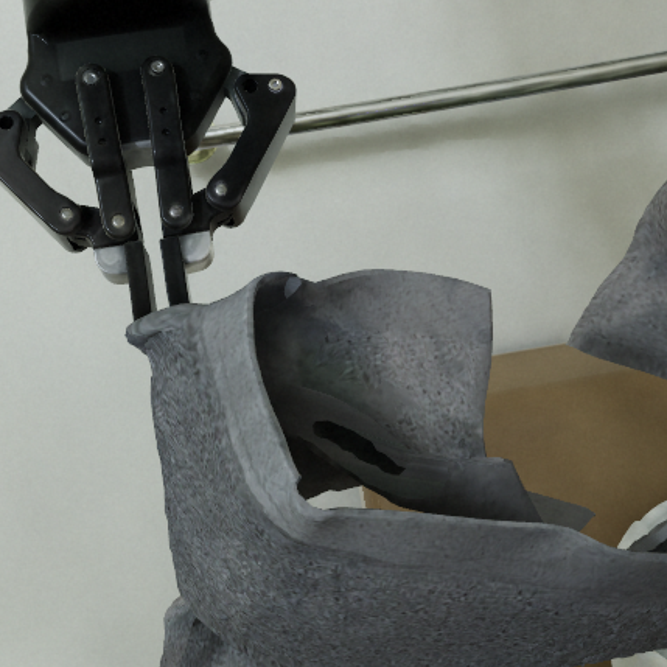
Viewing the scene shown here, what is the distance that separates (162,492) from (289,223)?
1.018ft

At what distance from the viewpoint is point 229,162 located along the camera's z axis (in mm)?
326

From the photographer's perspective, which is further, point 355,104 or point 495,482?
point 355,104

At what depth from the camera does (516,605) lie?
292mm

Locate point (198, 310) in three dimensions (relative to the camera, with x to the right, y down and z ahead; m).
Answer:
(-0.047, -0.008, 0.299)

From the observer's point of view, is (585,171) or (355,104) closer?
(355,104)

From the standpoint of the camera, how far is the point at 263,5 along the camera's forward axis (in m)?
0.774

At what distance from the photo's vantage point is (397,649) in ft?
0.997

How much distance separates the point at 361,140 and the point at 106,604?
0.555 metres

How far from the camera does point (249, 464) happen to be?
265 mm

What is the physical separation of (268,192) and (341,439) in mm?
520

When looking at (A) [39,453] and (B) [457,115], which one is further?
(A) [39,453]

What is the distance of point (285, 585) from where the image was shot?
281 millimetres

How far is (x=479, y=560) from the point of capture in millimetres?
277

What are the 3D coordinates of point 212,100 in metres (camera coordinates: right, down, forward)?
(-0.047, -0.091, 0.336)

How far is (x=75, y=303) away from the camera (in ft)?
2.776

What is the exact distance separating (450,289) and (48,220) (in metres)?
0.152

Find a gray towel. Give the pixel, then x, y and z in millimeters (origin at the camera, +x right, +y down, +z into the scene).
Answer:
(255,411), at (-24, 23, 265)
